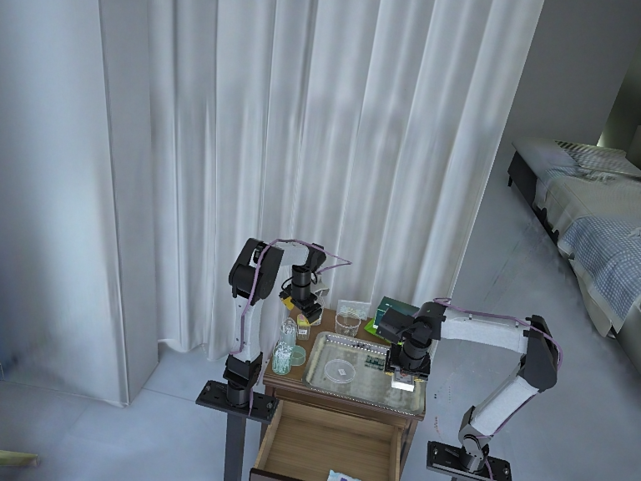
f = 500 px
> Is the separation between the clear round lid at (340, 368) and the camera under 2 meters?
yes
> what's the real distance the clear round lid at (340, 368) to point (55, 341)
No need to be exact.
1.1 meters
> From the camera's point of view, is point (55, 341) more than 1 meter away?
yes
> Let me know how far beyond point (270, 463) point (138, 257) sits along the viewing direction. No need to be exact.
0.3 meters
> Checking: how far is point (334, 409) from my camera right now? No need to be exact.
1.5 meters
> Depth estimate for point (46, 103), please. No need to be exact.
1.4 meters
